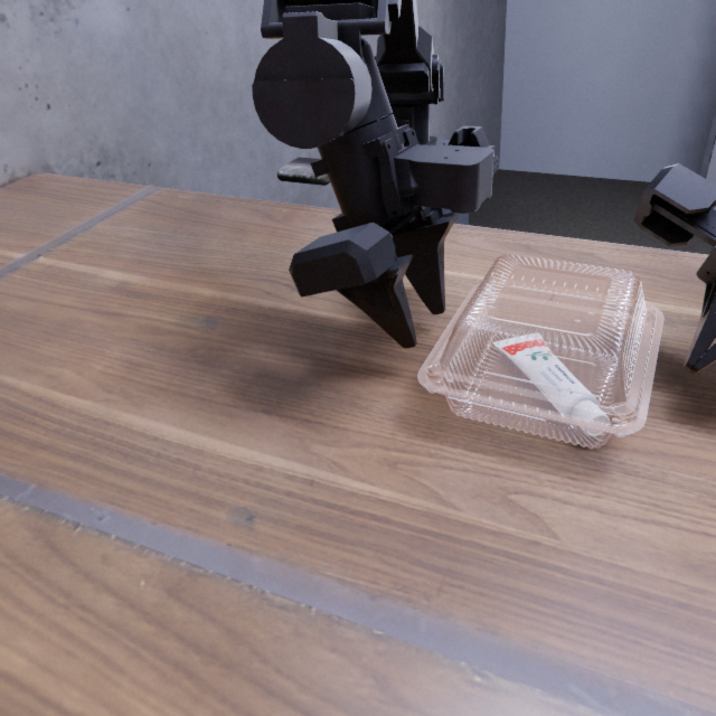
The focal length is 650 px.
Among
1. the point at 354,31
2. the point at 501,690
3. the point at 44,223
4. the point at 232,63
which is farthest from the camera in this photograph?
the point at 232,63

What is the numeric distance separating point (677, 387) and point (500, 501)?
17.2 cm

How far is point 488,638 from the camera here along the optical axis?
313 mm

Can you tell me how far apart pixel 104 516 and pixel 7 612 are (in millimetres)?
71

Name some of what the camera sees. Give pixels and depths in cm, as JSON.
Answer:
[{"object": "clear clamshell container", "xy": [518, 335], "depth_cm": 39.3}]

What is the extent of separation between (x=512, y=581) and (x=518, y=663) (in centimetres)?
4.5

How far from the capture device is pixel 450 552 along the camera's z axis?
35.5 cm

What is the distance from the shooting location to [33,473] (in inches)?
16.81

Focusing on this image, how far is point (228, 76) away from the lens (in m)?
1.28

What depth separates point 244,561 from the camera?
14.14 inches

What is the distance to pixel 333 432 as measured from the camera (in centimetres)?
44.2

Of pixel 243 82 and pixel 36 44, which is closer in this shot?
pixel 36 44

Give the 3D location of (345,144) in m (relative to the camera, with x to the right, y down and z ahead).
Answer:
(-0.008, -0.140, 0.427)

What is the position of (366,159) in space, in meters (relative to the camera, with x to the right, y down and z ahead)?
(0.006, -0.132, 0.429)

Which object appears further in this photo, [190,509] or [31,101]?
[31,101]

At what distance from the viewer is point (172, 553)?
0.37m

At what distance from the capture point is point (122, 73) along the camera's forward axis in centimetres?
104.8

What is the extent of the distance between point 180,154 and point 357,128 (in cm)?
86.8
